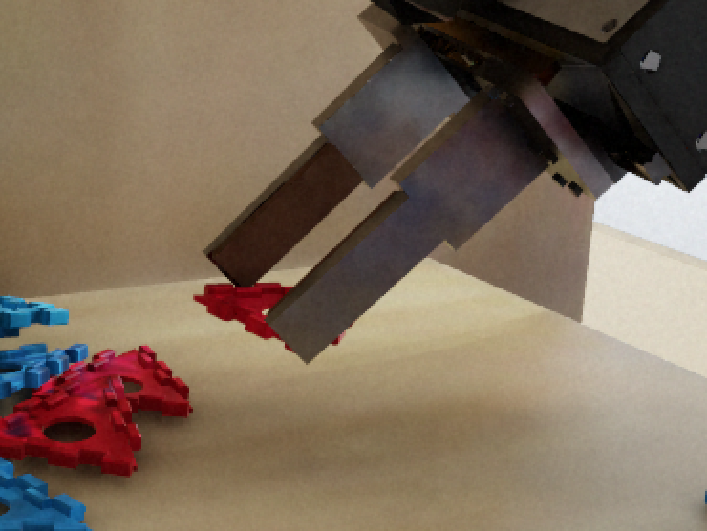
Looking at this photo, would you say the spot at (423, 237) is nearer to the camera than the spot at (31, 262)? Yes or no? Answer: Yes.
Seen from the camera, which is farther off, the spot at (434, 140) or the spot at (471, 356)? Answer: The spot at (471, 356).
For this image, determine the depth of the spot at (428, 348). Answer in mm. Answer: 515 mm.
Guess how far the spot at (537, 98) is from the lens. Answer in mm. Answer: 358 mm.
